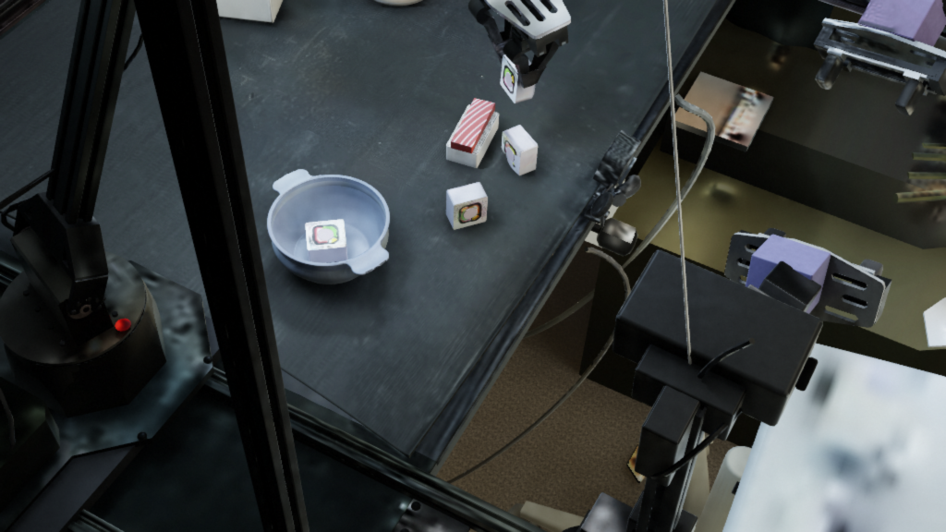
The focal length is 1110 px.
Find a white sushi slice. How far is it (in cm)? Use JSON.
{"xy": [518, 146], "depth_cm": 117.9}
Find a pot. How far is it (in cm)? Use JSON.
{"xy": [374, 215], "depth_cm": 113.6}
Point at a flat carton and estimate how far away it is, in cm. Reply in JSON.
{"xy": [728, 103], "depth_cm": 164.6}
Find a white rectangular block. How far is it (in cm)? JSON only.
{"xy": [491, 129], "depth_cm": 122.5}
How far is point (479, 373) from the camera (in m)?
1.04
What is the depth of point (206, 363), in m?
1.00
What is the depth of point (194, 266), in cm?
111.2
